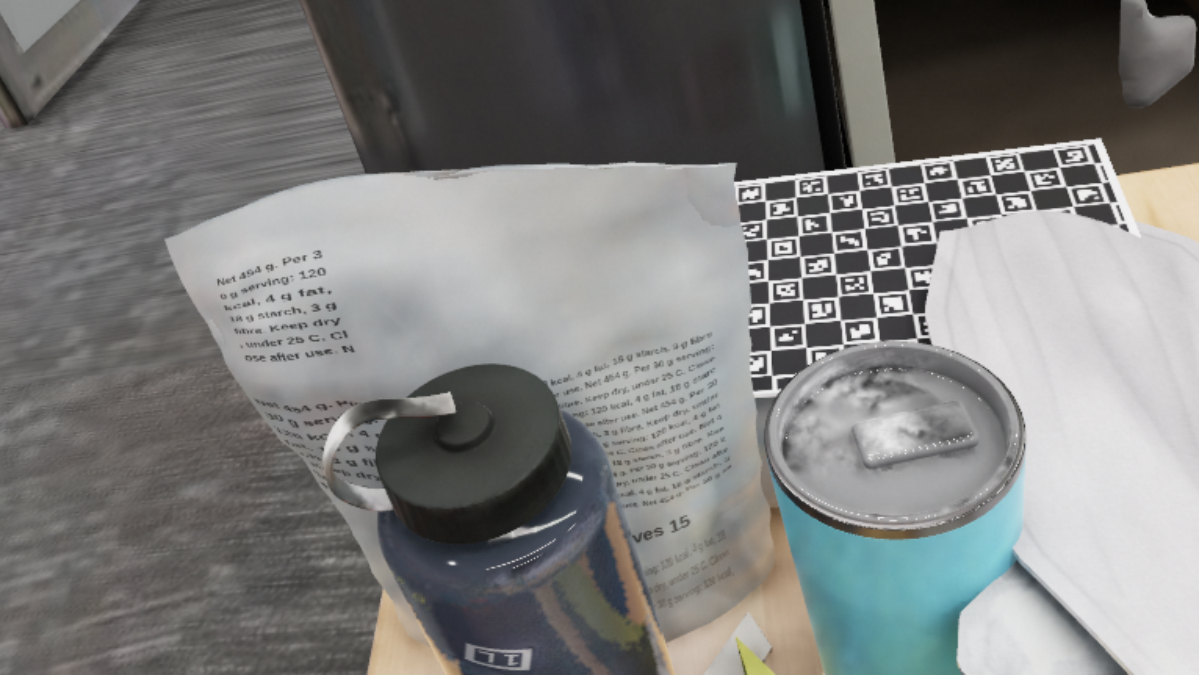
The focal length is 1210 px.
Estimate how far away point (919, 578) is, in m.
0.41
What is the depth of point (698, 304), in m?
0.48
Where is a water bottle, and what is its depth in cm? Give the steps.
Pixel: (559, 597)
Opposite edges: (394, 578), (622, 502)
Size in pixels = sqrt((622 - 394)^2 + (578 - 502)^2) = 240 px
Real size ≈ 8.9 cm
Depth = focal length * real size / size in pixels = 1210 * 8.9 / 240 = 44.9 cm
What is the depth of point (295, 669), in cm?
188.7
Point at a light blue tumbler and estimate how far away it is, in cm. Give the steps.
Pixel: (877, 489)
Opposite edges: (779, 508), (1023, 508)
Size in pixels = 1023 - 779 = 244 px
Real size ≈ 8.1 cm
Depth = focal length * real size / size in pixels = 1210 * 8.1 / 244 = 40.2 cm
